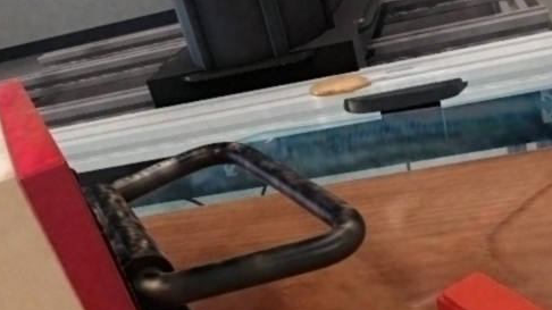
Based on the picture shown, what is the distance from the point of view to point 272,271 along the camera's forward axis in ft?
0.51

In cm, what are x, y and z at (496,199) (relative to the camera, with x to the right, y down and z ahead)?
(8.2, 1.6, 23.4)

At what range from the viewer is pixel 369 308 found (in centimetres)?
19.7

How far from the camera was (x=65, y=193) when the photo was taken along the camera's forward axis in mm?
125

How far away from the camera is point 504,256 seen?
0.661 feet

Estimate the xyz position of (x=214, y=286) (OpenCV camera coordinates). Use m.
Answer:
(-0.014, 0.031, 0.155)

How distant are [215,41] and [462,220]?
0.716 feet

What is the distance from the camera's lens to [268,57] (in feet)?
1.30

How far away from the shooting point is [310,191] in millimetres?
190

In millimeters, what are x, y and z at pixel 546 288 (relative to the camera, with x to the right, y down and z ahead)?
(79, 39, 181)

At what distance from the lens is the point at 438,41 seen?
16.46 inches

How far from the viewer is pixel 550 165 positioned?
0.807ft

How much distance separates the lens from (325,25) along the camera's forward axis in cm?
41.7
